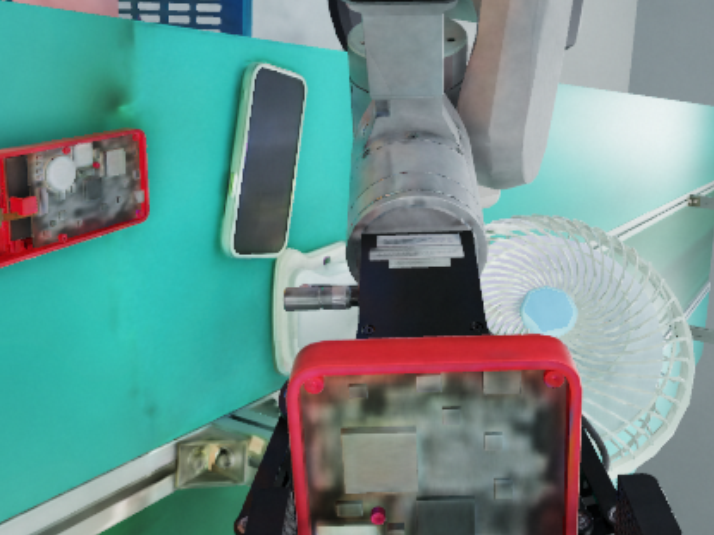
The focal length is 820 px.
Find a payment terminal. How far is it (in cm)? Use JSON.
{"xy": [16, 219], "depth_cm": 45.5}
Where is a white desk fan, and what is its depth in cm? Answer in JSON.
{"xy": [616, 391], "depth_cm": 56.4}
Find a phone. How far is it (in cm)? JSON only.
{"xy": [272, 167], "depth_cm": 66.1}
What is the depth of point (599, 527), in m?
0.218
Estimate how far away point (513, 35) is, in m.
0.380
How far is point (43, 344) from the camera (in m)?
0.497
